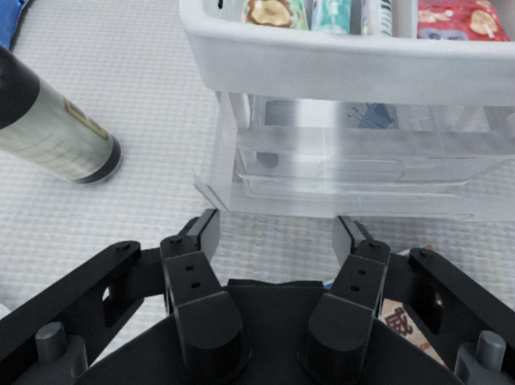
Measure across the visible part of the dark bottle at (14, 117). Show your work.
Actual span ~ 6.7 cm
Endpoints: (0, 150), (35, 72)
Span in the image = sqrt((35 - 0)**2 + (150 - 72)**2) = 85 px
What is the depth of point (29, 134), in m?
0.196
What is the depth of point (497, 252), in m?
0.274
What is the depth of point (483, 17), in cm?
11.9
